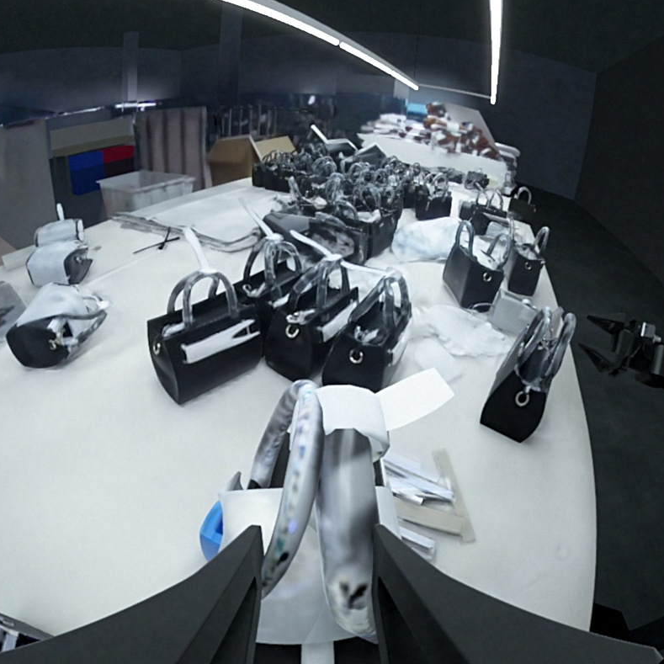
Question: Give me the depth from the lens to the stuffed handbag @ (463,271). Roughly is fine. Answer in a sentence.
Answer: Along the camera's viewing axis, the stuffed handbag @ (463,271) is 96 centimetres out.

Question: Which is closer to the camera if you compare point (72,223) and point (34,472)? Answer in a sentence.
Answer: Looking at point (72,223) and point (34,472), what sits nearer the lens is point (34,472).

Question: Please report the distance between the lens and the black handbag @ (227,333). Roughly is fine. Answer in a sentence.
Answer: From the look of it, the black handbag @ (227,333) is 57 centimetres from the camera.

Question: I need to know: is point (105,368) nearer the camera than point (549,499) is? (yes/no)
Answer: no

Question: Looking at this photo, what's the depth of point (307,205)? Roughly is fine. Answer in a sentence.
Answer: Point (307,205) has a depth from the camera of 120 centimetres.

